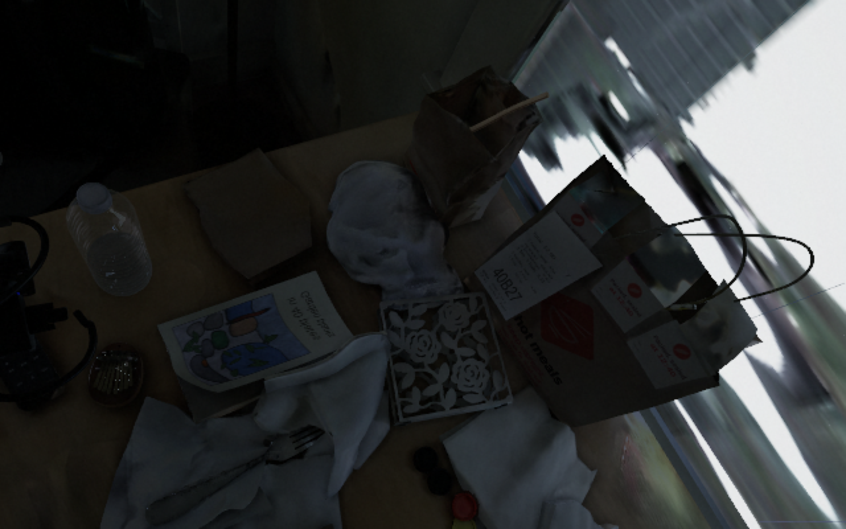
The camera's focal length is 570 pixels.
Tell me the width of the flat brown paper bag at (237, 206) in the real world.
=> Just about 13.7 centimeters.
